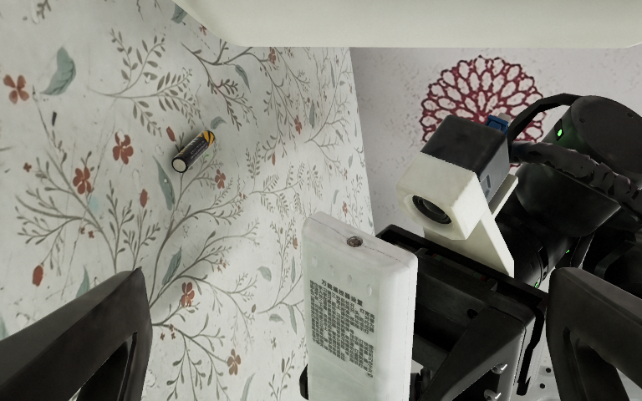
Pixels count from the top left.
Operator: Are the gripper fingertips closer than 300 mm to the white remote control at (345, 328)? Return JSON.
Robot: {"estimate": true}
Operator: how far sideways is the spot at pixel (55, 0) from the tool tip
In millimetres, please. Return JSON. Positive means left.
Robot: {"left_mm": 124}
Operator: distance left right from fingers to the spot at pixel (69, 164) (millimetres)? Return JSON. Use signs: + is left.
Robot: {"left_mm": 117}
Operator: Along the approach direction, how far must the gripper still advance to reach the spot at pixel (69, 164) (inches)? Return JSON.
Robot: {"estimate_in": 5.6}
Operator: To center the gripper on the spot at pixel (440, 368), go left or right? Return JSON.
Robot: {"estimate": "right"}
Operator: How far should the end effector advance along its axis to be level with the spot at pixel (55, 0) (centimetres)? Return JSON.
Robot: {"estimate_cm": 18.0}
